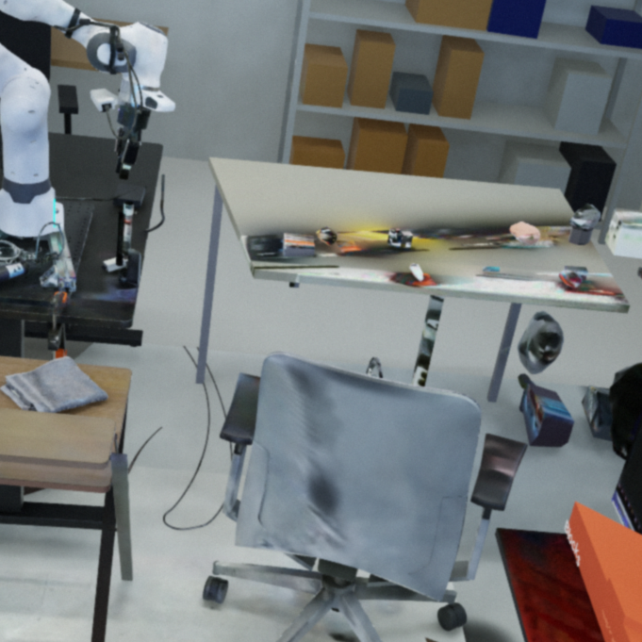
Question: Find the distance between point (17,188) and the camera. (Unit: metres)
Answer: Its depth is about 2.75 m.

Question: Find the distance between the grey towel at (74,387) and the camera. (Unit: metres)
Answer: Its depth is about 2.45 m.

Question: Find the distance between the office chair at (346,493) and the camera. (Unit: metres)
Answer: Its depth is about 2.39 m.

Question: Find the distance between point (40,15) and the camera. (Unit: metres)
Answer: Its depth is about 2.54 m.

